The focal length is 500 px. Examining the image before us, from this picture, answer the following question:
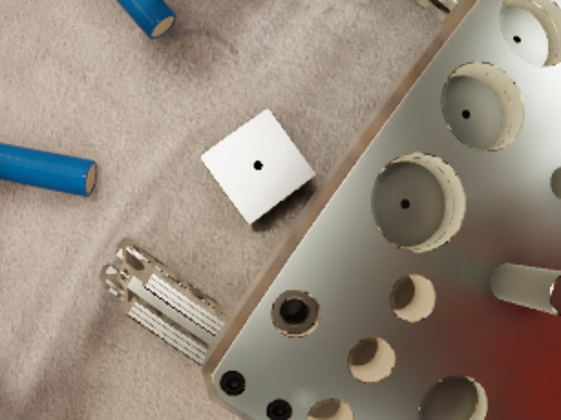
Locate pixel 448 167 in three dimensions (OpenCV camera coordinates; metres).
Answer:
(0.068, -0.018, 0.196)

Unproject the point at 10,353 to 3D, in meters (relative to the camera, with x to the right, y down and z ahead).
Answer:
(-0.152, 0.075, 0.242)

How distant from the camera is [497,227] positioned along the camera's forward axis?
7.71 inches

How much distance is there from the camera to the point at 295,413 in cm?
18.8

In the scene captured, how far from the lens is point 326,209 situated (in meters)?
0.19

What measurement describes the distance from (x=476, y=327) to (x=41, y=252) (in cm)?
21.7

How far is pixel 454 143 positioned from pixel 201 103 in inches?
5.13

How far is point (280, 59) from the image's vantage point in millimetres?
256

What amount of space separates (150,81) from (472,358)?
0.21 metres

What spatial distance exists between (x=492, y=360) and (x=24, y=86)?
10.71 inches

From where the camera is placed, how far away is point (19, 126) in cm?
24.6

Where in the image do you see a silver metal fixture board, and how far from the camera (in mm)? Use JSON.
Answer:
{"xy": [443, 377], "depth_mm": 193}

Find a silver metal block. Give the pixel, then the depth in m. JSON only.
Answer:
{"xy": [251, 152], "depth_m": 0.222}

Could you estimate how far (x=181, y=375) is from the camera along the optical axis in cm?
24.9

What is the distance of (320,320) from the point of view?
190 mm

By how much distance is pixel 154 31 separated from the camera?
24.0cm
